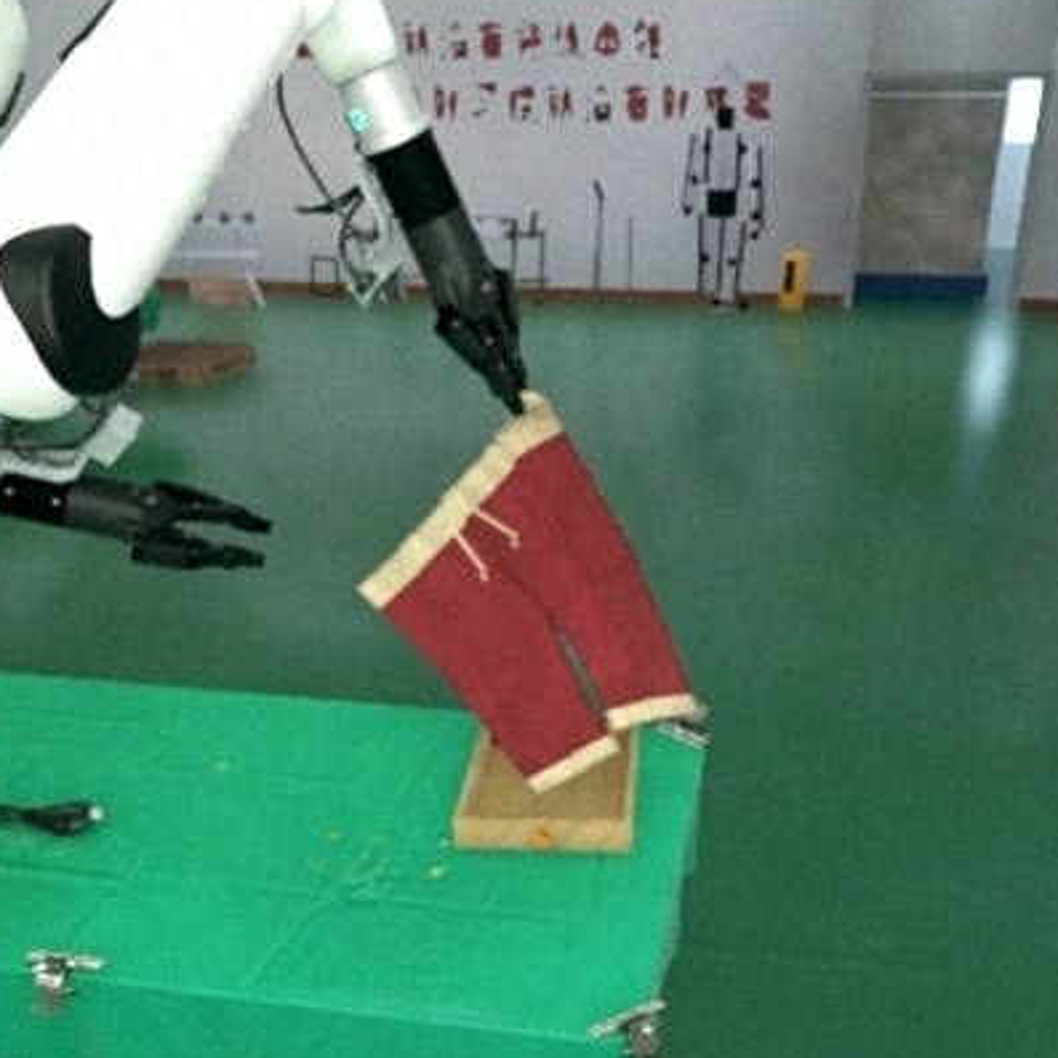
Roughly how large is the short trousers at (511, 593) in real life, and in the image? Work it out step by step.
Actual span ~ 34.4 cm
Edges: (450, 490), (608, 756)
Span in the image = sqrt((608 - 450)**2 + (756 - 490)**2) = 309 px
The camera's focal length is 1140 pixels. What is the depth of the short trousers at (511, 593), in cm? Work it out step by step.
Distance = focal length * actual span / span in the image = 1140 * 34.4 / 309 = 126.9 cm
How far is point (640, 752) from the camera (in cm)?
151.1
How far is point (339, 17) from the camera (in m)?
0.890
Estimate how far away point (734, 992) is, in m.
2.097
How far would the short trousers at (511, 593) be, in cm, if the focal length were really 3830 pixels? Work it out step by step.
Distance = focal length * actual span / span in the image = 3830 * 34.4 / 309 = 426.4 cm
